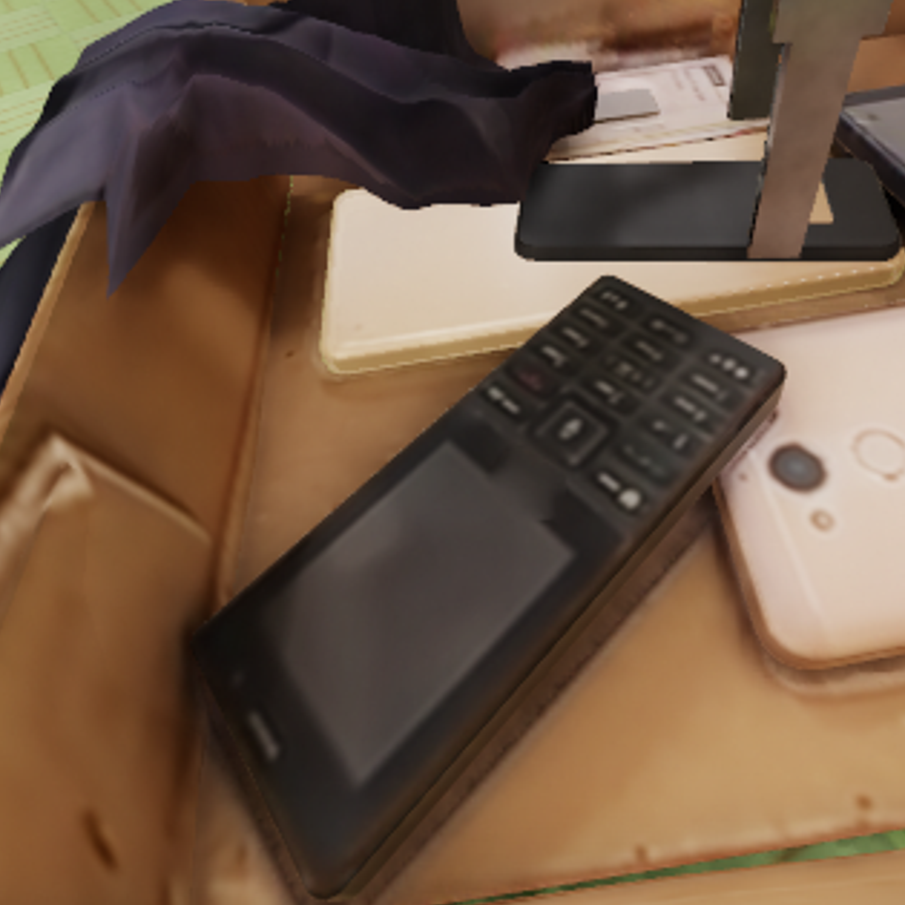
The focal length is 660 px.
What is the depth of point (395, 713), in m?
0.118
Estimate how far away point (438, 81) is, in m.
0.206
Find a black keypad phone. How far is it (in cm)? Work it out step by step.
Pixel: (616, 389)
Edges: (255, 788), (669, 304)
Size in pixels = sqrt((669 - 255)^2 + (788 - 304)^2) = 637 px
Real size: about 13.3 cm
Depth = focal length * real size / size in pixels = 660 * 13.3 / 637 = 13.8 cm
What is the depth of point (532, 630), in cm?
12.3
